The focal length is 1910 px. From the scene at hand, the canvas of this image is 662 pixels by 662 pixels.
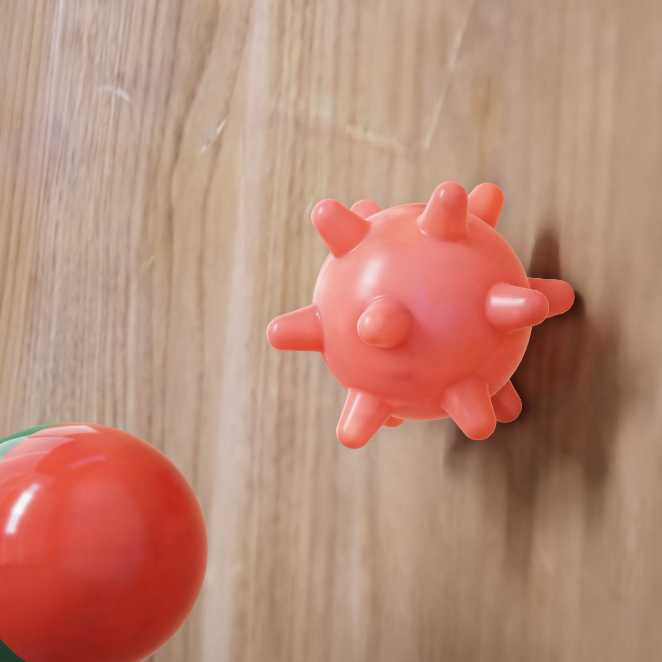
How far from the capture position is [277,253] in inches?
21.14

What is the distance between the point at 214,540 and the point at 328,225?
142mm

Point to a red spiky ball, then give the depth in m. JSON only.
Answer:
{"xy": [400, 287], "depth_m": 0.419}

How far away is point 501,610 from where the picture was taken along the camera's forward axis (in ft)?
1.485

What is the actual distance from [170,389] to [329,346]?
142 millimetres

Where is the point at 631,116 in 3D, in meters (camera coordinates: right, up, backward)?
(0.070, 0.050, -0.446)

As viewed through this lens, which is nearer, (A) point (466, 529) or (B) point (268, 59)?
(A) point (466, 529)

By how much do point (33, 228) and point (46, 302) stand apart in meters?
0.029

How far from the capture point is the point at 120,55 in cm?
61.3

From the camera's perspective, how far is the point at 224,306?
55.1 cm

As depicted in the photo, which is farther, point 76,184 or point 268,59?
point 76,184

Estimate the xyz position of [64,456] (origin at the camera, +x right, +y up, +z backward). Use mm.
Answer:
(-55, -26, -396)

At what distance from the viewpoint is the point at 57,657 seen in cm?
39.5

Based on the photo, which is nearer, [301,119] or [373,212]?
[373,212]

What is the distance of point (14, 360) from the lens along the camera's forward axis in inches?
24.88

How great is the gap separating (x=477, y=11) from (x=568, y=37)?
0.113 ft

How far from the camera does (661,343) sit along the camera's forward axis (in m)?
0.429

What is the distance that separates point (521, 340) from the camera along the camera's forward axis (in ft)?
1.417
